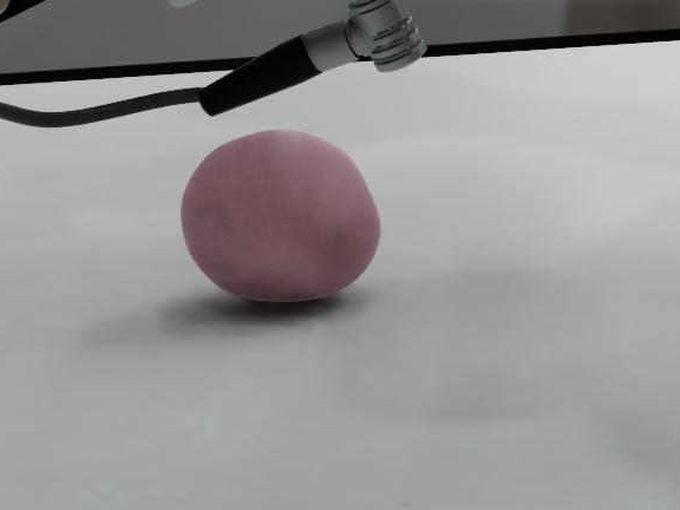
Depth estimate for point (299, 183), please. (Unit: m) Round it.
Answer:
1.14 m
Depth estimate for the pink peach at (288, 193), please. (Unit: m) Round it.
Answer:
1.13 m
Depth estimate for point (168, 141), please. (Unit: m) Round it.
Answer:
1.48 m
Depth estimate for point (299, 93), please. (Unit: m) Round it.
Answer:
1.57 m
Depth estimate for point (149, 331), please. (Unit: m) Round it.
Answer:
1.15 m
